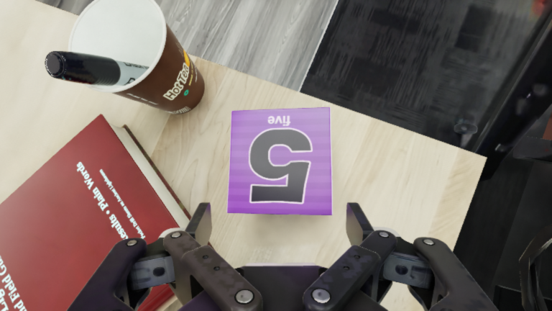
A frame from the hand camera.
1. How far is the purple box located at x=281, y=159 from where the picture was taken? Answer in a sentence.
That's 222 mm.
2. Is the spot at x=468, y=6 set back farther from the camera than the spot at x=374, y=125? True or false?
True.
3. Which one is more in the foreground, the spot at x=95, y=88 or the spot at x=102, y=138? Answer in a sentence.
The spot at x=95, y=88 sits closer.
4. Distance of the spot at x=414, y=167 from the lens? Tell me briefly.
Close to 281 mm.
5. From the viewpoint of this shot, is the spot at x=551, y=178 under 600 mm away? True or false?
False.
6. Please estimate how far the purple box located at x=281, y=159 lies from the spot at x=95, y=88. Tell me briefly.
Estimated: 159 mm.
